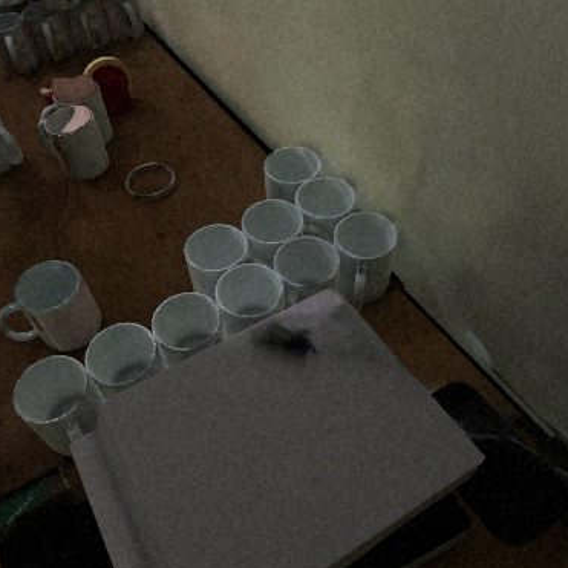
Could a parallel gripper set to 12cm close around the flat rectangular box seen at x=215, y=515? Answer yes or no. no
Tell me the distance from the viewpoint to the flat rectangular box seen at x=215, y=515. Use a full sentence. The camera is separated from the flat rectangular box seen at x=215, y=515 by 43.0cm.
